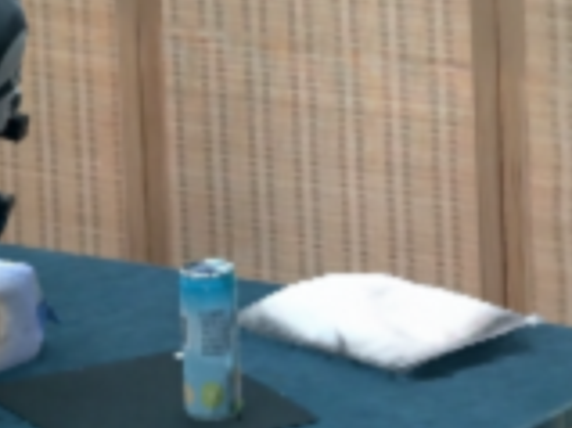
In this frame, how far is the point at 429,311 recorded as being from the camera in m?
4.65

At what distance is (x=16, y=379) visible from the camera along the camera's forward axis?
4.63m

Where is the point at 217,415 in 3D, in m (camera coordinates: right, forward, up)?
(-0.067, 4.461, -0.197)

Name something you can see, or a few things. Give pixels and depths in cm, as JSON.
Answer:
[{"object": "white bag", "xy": [415, 314], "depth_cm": 464.5}, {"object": "blue drink can", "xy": [210, 307], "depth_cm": 443.4}]

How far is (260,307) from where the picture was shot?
475.0cm

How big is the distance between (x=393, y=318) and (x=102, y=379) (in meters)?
0.30

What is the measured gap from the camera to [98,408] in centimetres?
452.5

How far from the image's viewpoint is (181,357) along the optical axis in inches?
184.17

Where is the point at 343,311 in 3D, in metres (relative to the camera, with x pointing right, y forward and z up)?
(0.059, 4.675, -0.099)

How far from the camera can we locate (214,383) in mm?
4452

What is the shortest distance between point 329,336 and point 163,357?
17.2cm

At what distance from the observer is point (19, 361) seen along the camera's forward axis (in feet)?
15.35

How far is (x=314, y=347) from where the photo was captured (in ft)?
15.35
